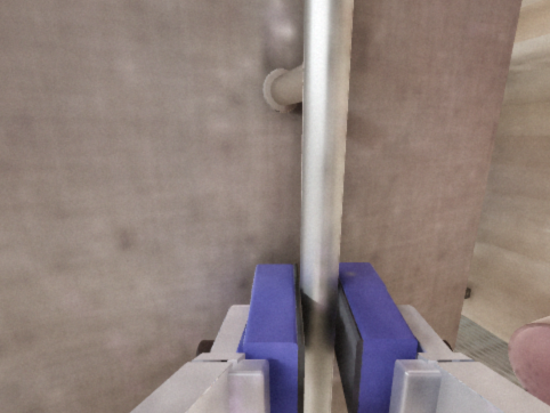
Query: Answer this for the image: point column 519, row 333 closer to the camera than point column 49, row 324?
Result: No.
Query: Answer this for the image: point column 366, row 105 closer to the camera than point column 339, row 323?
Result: No.
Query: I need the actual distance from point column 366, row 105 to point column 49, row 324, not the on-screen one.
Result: Roughly 4.2 in.
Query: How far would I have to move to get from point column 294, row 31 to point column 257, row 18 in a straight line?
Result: Roughly 0.4 in.
